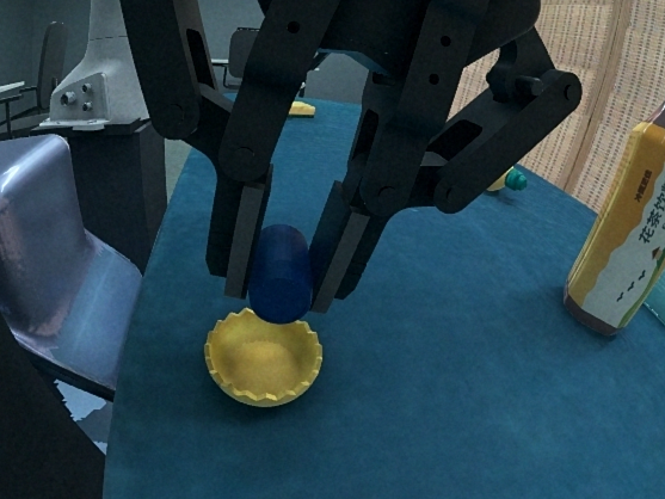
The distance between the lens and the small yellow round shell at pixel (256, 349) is 13.8 cm.
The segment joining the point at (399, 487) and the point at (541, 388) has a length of 10.0 cm.
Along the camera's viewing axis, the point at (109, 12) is 31.5 cm out.
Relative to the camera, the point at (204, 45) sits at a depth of 7.1 cm.
